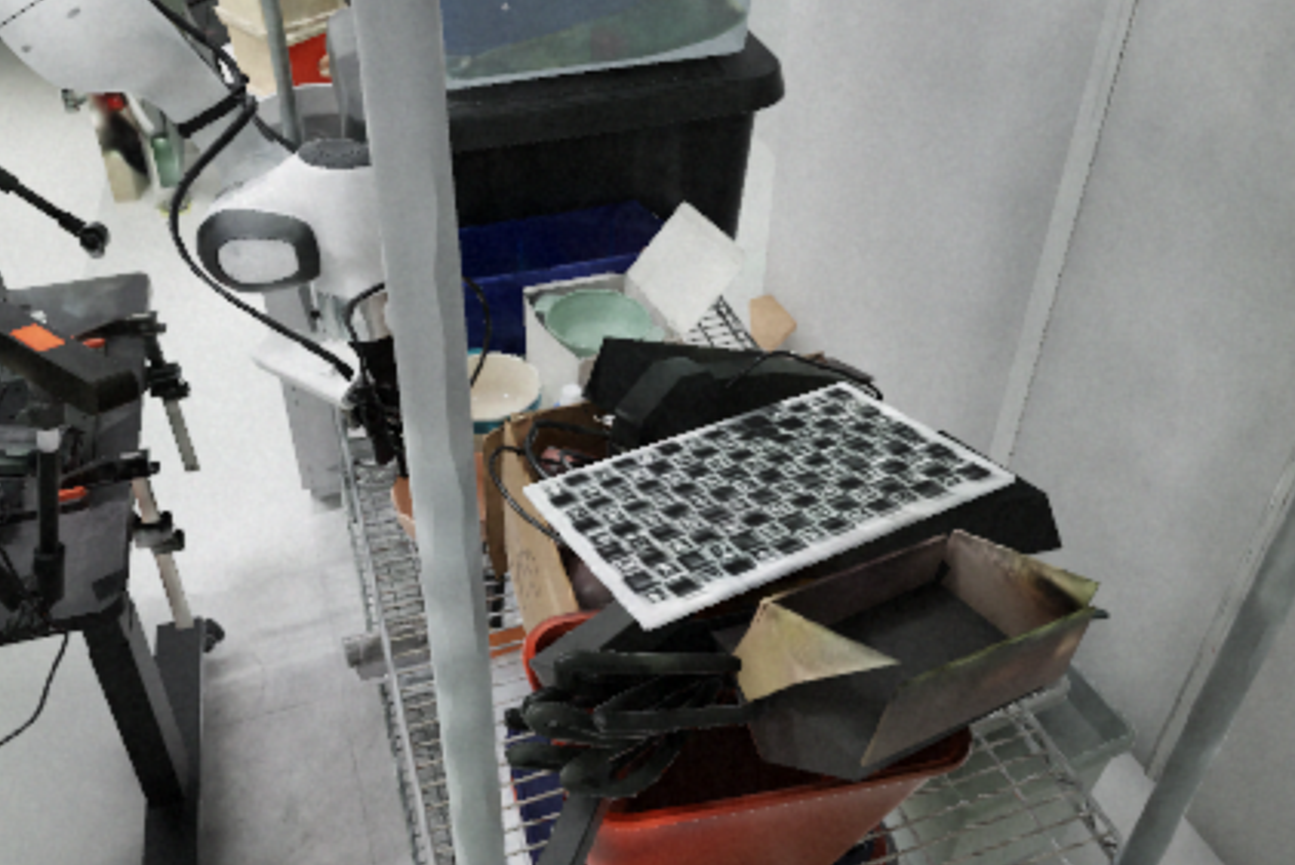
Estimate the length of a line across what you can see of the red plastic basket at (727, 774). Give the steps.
Actual size ≈ 31.7 cm
Edge pixels: (553, 772), (1070, 662)
Size in pixels = √((1070 - 553)² + (772 - 662)²) = 529 px
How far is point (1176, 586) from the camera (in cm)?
164.4
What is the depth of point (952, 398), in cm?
209.8
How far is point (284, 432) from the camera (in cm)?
242.0
